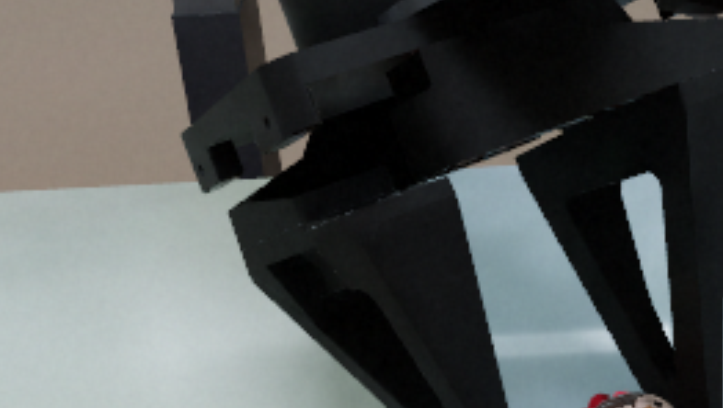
Query: the depth at point <694, 403>? Report lengths in metres. Just the number.
Result: 0.265
Query: Tell me how far into the scene point <702, 59> sits, measured from the camera. Report lengths in metres. Just the number.
Result: 0.246
Query: how far is it point <517, 20> to point <362, 332>
Report lengths in metres. Just the number.
Result: 0.074
Query: Let me know the depth of point <517, 20>. Report lengths in metres. Just the number.
Result: 0.231
